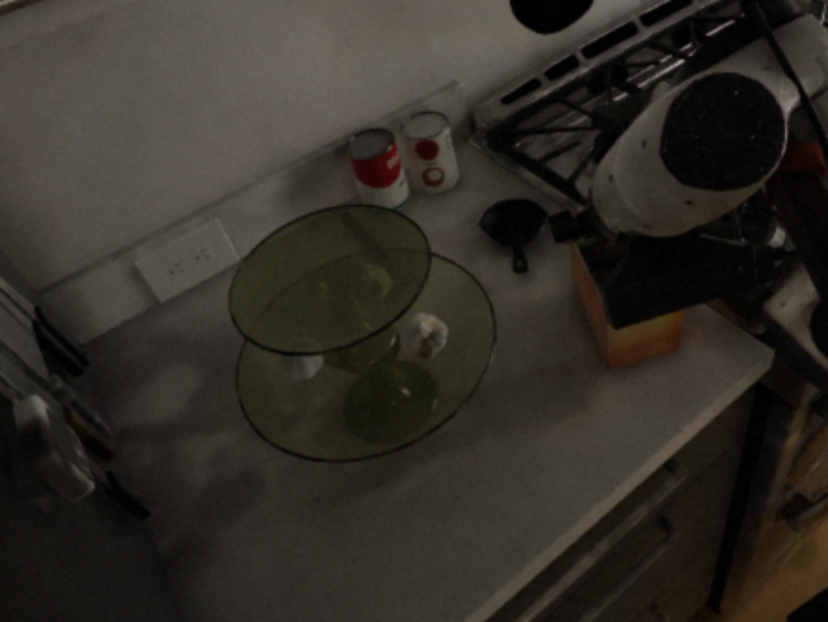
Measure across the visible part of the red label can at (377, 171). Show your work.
True size ≈ 7.1 cm
Endpoints: (355, 178), (401, 165)
Apparent size = √((401 − 355)² + (178 − 165)²) = 48 px
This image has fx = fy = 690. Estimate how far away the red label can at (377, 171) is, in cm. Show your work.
Depth = focal length × true size ÷ apparent size = 690 × 7.1 ÷ 48 = 102.1 cm
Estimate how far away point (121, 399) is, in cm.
88.2
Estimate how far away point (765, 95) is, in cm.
39.7
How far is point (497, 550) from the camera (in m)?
0.678
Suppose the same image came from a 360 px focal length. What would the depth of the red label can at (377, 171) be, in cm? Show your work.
Depth = focal length × true size ÷ apparent size = 360 × 7.1 ÷ 48 = 53.2 cm
